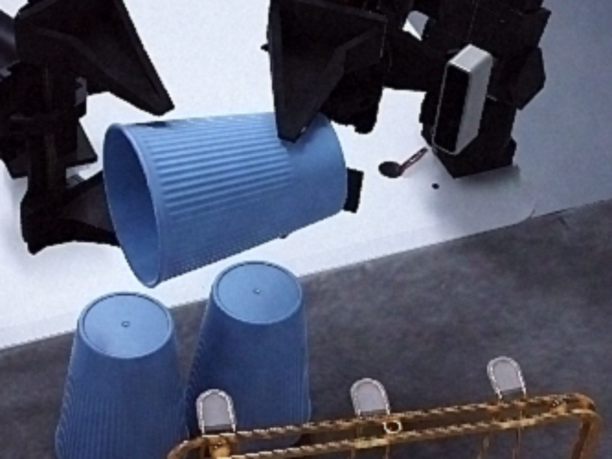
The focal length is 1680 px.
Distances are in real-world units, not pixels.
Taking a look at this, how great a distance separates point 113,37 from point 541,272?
0.47 m

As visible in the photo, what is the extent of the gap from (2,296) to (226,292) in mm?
200

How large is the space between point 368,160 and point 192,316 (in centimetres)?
21.4

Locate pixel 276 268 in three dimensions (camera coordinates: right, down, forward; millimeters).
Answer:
(-18, 24, 1037)

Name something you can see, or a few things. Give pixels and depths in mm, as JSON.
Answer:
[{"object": "blue cup", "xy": [144, 379], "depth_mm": 982}]

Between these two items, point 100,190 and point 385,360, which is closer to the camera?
point 100,190

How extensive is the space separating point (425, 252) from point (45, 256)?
0.27m

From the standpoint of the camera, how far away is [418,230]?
4.033 feet

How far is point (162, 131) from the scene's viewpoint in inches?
32.36

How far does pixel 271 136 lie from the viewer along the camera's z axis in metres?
0.84

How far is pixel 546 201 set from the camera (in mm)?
2444

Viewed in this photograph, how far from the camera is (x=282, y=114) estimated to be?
0.84 m

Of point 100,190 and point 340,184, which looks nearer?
point 340,184

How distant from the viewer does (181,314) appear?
114.9 centimetres

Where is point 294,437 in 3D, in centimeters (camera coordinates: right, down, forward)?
(-0.7, 13.3, 107.1)

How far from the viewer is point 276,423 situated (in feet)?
3.45

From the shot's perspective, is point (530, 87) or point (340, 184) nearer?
point (340, 184)

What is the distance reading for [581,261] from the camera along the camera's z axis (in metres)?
1.23
